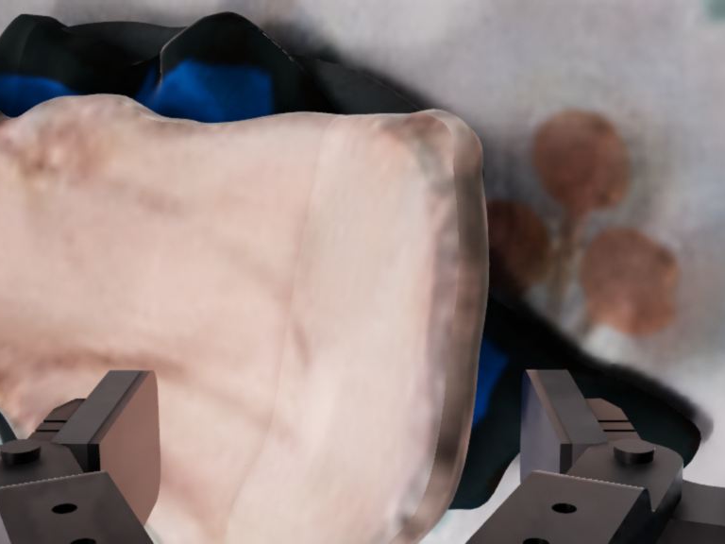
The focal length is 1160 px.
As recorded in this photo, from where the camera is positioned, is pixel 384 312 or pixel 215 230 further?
pixel 215 230

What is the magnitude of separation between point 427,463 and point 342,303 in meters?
0.04

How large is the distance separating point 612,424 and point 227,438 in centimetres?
8.2

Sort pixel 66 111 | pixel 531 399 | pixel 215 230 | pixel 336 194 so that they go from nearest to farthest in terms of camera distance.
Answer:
pixel 531 399
pixel 336 194
pixel 215 230
pixel 66 111

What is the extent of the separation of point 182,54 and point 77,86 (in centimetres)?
3.3

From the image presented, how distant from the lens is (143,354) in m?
0.24

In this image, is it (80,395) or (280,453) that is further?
(80,395)

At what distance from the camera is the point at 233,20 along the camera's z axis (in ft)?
0.80

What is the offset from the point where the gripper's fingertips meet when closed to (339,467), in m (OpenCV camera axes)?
(0.000, 0.006, 0.003)

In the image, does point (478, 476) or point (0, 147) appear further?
point (0, 147)

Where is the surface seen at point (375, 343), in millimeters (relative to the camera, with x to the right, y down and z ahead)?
(2, 11, 184)

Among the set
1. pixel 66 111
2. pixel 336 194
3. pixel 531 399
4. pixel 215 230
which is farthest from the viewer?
pixel 66 111

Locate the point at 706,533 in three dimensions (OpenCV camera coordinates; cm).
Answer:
(4.0, 3.1, 13.5)

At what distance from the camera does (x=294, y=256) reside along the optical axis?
0.21m

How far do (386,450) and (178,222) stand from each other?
78 mm

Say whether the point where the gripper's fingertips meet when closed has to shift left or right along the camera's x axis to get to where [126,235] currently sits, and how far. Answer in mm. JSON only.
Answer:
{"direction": "left", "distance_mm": 45}

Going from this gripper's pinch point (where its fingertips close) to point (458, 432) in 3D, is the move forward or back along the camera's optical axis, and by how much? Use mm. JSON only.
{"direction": "back", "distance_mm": 20}

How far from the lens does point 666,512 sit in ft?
0.44

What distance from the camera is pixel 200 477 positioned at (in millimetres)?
220

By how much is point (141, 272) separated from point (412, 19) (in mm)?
75

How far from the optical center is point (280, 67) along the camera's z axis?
9.43 inches

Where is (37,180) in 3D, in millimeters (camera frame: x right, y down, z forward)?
(-72, -20, 256)

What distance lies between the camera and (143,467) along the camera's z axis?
0.584 ft

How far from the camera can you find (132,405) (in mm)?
170

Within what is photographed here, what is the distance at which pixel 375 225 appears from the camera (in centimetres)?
18.9

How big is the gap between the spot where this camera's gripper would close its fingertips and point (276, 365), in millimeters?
33

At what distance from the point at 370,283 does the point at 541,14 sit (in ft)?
0.20
